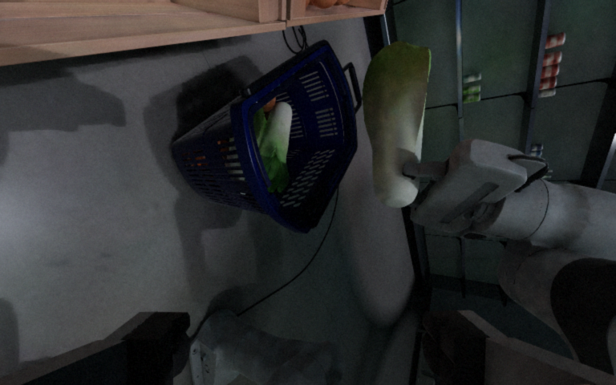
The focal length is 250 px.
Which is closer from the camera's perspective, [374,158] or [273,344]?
[374,158]

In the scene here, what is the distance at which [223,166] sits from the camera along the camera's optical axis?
51.1 centimetres

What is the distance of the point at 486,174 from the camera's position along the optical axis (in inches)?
10.69

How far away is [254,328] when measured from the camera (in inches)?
27.64

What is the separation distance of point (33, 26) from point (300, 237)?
107.0cm

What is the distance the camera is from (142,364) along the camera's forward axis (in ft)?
0.213

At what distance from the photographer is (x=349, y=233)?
5.283 ft

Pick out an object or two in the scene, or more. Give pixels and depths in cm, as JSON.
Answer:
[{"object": "blue basket", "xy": [253, 98], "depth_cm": 42.4}]

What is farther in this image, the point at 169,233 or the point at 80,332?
the point at 169,233

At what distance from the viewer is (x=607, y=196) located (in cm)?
29.6

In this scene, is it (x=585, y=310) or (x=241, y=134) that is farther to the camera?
(x=241, y=134)

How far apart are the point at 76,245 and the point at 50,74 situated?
334 millimetres

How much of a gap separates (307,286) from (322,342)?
553mm

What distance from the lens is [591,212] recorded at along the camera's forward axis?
28.7 centimetres

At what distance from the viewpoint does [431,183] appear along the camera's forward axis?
14.48 inches

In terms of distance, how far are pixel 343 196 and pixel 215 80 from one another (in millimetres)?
991

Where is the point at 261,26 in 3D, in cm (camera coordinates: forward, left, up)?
(23.6, 4.5, 15.8)

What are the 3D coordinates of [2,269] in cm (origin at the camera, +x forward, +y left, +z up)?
(42.5, 52.3, -13.1)
